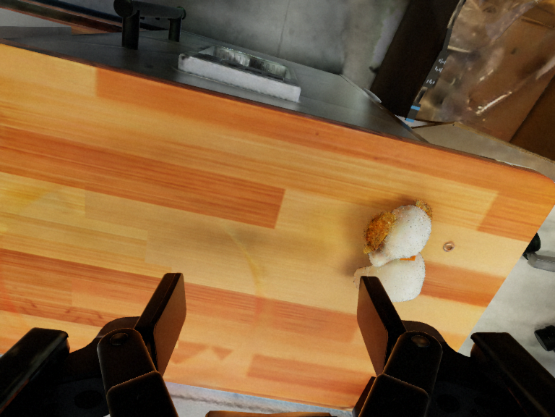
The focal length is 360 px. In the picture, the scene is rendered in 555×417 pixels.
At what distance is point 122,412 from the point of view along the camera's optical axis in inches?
2.88

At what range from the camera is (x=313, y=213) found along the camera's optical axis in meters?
0.23

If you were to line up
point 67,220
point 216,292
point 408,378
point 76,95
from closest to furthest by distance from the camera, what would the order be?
point 408,378
point 76,95
point 67,220
point 216,292

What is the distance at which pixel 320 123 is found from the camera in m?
0.20

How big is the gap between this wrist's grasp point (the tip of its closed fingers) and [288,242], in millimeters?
89

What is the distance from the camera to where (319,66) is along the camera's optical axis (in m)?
0.73

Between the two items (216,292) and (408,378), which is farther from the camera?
(216,292)

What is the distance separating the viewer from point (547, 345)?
1.03 m

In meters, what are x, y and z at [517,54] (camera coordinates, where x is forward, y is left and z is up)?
(0.710, -0.479, 0.307)

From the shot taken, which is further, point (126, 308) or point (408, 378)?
point (126, 308)

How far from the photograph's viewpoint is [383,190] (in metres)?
0.23

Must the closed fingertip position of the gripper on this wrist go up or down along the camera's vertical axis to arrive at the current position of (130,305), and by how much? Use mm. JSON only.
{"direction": "down", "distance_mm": 41}

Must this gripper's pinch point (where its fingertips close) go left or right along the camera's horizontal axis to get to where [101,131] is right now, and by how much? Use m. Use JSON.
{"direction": "left", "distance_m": 0.100}

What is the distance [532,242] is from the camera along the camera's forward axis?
2.836ft

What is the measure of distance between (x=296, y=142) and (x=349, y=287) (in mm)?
117

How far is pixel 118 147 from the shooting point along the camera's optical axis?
213mm

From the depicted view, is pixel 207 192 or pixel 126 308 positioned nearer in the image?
pixel 207 192

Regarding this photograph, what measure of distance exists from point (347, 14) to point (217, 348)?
0.65 m

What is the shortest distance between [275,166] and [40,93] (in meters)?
0.14

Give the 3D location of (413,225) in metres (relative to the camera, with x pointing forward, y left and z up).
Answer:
(0.197, -0.076, -0.009)

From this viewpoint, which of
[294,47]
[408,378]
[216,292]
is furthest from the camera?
[294,47]

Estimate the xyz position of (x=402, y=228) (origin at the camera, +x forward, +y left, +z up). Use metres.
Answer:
(0.196, -0.069, -0.011)

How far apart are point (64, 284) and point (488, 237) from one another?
302 mm

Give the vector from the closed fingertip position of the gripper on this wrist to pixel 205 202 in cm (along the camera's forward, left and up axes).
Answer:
(7.4, 4.4, 3.7)

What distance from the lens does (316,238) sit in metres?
0.24

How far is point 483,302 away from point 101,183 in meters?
0.28
